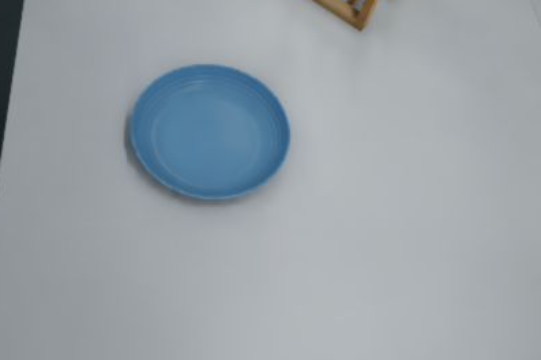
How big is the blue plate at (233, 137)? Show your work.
True size ≈ 19.9 cm
Edges: (129, 131), (289, 131)
Apparent size = 289 - 129 = 160 px
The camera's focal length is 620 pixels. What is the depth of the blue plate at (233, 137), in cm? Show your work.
Depth = focal length * true size / apparent size = 620 * 19.9 / 160 = 77.1 cm
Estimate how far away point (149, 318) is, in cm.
66.7
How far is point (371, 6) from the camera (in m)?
0.900
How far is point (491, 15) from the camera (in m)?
1.022
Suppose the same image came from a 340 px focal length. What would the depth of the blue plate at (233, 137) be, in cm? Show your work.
Depth = focal length * true size / apparent size = 340 * 19.9 / 160 = 42.3 cm
